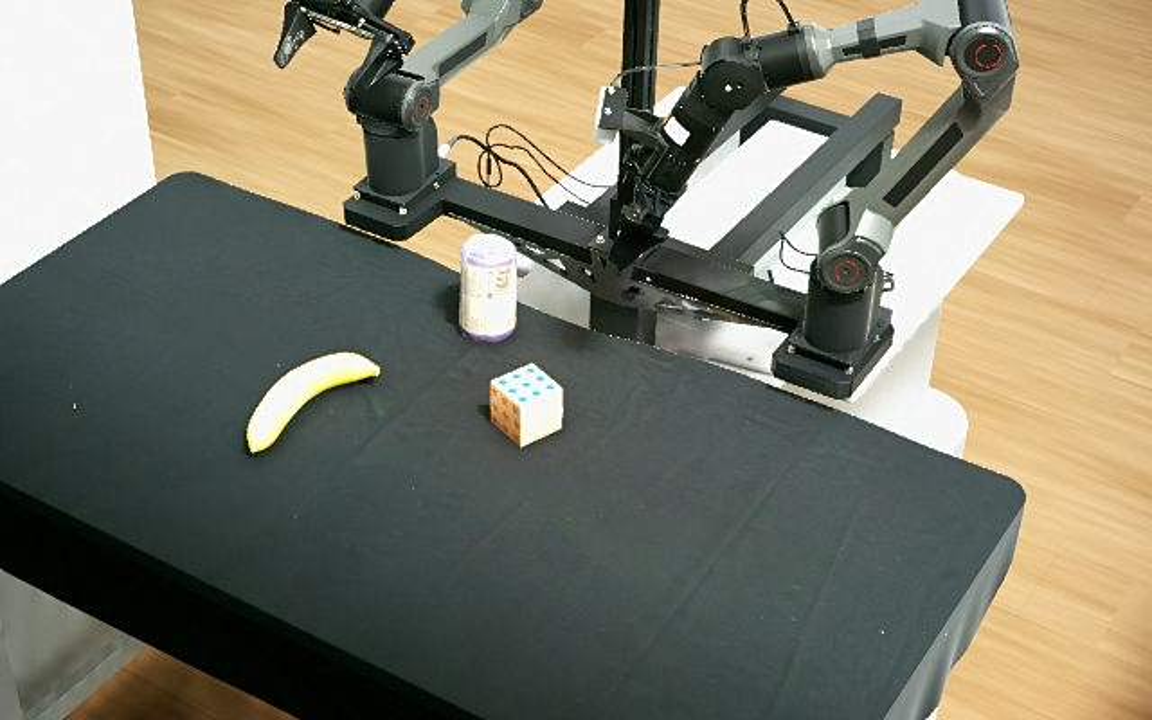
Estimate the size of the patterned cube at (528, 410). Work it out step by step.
Real size ~ 7.8 cm
Endpoints: (511, 372), (541, 437)
Size in pixels = sqrt((541 - 511)**2 + (437 - 372)**2) = 72 px
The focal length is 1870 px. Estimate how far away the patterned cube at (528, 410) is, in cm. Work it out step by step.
Distance from the camera = focal length * real size / size in pixels = 1870 * 7.8 / 72 = 202.6 cm
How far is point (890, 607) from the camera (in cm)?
184.5
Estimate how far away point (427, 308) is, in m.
2.236
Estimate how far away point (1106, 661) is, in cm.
282.2
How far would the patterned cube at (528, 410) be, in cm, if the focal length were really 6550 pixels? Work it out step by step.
Distance from the camera = focal length * real size / size in pixels = 6550 * 7.8 / 72 = 709.6 cm
